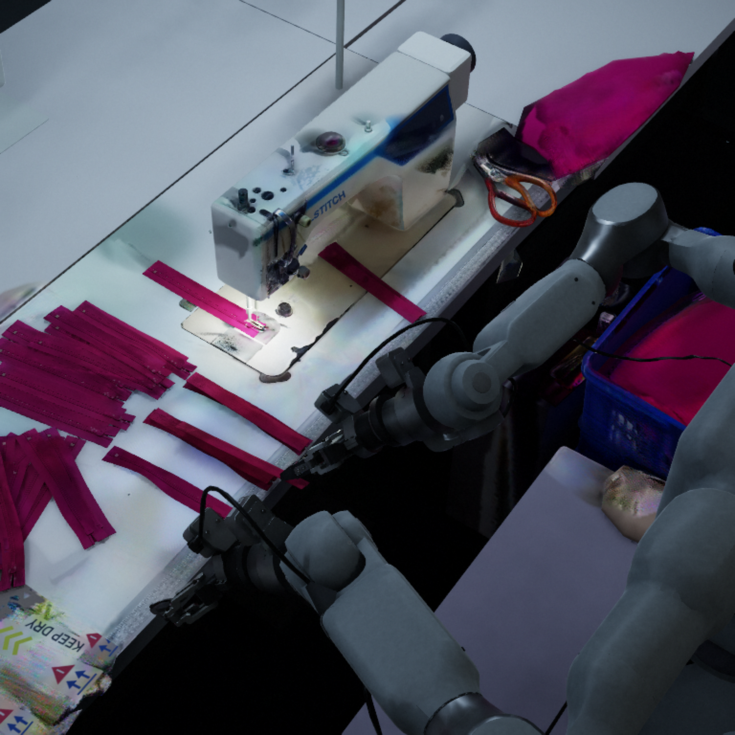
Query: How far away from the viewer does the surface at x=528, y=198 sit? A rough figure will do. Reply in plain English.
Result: Depth: 2.4 meters.
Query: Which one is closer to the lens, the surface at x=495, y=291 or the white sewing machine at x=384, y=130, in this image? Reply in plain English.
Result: Pretty sure it's the white sewing machine at x=384, y=130.
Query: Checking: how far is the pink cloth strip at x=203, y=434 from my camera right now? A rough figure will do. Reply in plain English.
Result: The camera is 2.0 meters from the pink cloth strip at x=203, y=434.
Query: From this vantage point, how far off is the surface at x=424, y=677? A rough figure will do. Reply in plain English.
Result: Somewhere near 1.4 meters.
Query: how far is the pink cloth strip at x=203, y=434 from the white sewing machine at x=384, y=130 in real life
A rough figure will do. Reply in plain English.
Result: 0.5 meters
